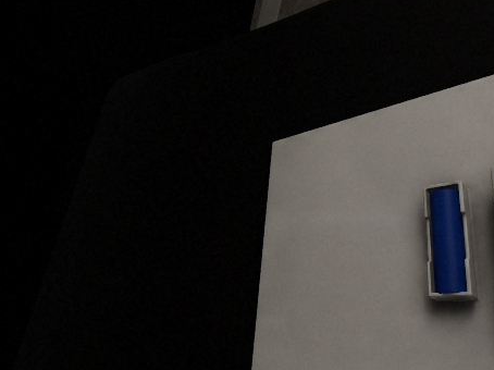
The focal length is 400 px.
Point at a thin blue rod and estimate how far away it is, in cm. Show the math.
Location: (445, 236)
Edge pixels: (445, 189), (451, 293)
Size in the image = sqrt((451 - 445)^2 + (293 - 189)^2) = 104 px
Actual size: about 4.9 cm
Depth = focal length * actual size / size in the image = 400 * 4.9 / 104 = 18.8 cm
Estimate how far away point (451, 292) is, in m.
0.176
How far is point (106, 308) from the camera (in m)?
0.355
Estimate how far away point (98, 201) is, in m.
0.424
